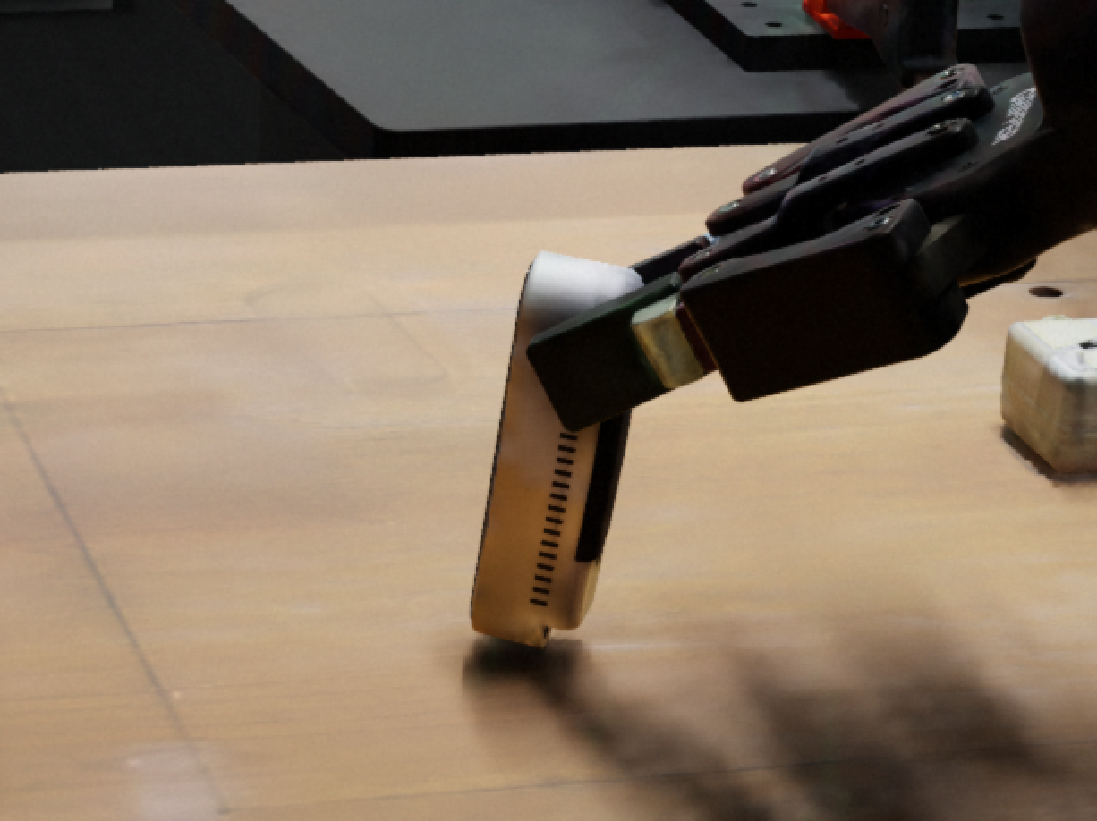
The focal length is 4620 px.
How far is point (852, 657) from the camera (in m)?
1.03
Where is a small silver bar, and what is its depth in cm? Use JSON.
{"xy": [532, 550], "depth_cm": 100.1}
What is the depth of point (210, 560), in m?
1.06
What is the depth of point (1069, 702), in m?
1.01
